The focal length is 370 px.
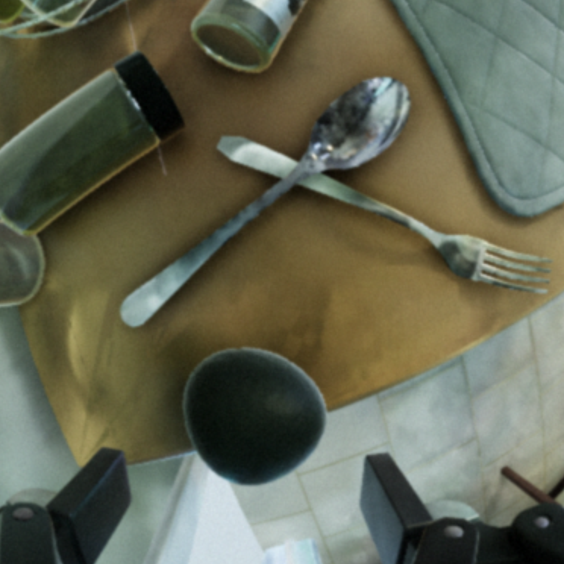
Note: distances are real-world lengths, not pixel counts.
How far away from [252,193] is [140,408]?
0.120 m

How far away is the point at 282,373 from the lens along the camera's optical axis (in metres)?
0.135

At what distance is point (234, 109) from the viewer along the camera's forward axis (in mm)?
166

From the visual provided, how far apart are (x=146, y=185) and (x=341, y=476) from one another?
1193 mm

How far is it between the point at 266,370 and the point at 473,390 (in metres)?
1.238

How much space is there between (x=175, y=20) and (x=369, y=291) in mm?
181

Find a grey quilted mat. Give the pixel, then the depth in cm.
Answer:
(546, 129), 17.0 cm

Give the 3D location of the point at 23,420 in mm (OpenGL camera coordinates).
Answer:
(-136, -82, -156)

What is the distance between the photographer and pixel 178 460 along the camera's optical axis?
346mm

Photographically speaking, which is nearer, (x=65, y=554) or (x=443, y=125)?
(x=65, y=554)

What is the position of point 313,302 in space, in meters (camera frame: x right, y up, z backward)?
(0.015, -0.010, -0.173)

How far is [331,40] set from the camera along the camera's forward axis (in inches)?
6.54

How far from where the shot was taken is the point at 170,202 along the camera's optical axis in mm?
167

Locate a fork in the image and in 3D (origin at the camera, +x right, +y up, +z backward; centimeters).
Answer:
(460,256), at (9.1, 1.0, -17.3)

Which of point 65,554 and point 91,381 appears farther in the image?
point 91,381

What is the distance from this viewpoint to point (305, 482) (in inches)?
42.87

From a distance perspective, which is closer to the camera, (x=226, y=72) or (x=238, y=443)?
(x=238, y=443)

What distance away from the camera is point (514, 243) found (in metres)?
0.179

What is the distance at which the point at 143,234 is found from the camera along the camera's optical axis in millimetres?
165
